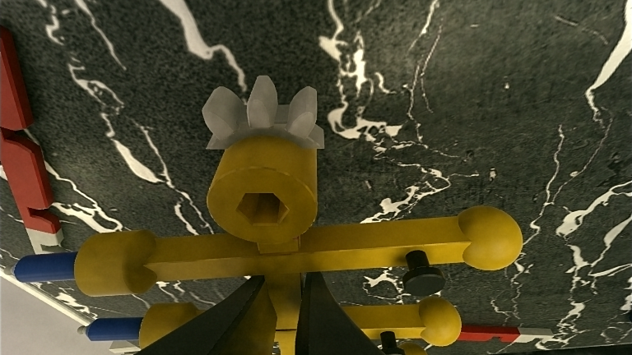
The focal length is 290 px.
### How far off is the notched red bar located at column 479, row 332 from the hand's fingertips?
About 21.1 cm

